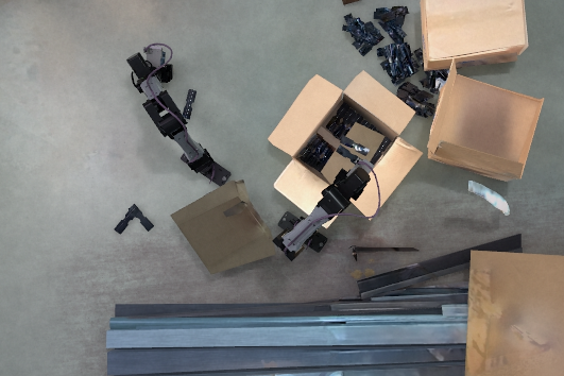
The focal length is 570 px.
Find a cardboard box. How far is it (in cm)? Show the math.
Location: (501, 131)
Edges: (436, 106), (533, 136)
Apparent size = √((533 − 436)² + (136 − 106)²) = 102 px
Real size ≈ 36.9 cm
Depth = focal length × real size / apparent size = 570 × 36.9 / 102 = 206.2 cm
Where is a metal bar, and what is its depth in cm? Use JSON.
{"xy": [131, 360], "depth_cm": 212.2}
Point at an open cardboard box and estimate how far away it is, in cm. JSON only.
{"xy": [294, 175], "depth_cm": 213.9}
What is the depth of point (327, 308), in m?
2.198
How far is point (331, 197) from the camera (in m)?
1.712
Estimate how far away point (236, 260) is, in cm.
214.5
